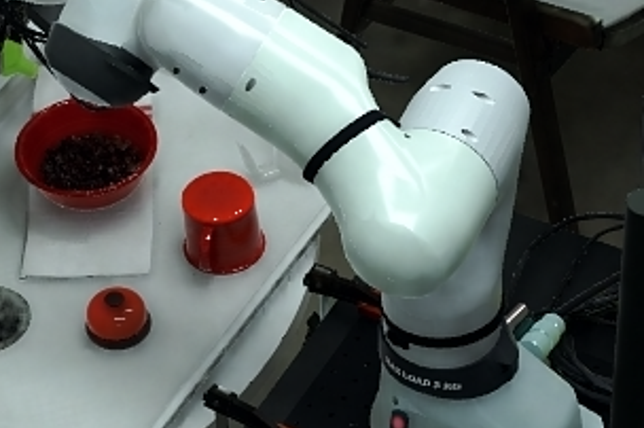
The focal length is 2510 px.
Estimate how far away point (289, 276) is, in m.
2.745
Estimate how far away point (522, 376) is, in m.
2.348
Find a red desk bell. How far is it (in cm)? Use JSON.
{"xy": [111, 310], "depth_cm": 267.8}
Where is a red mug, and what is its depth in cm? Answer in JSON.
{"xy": [221, 240], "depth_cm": 271.9}
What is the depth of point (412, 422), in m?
2.354
